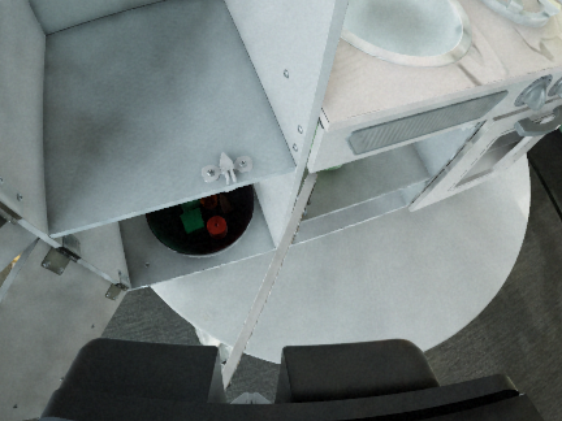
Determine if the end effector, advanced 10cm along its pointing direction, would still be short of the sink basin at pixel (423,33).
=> Yes
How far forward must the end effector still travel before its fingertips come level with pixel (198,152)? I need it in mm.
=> Approx. 237mm
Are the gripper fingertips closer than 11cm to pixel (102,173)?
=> No
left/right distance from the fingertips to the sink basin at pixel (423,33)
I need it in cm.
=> Right 18.9cm
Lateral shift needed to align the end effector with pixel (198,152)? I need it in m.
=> Left 0.050m
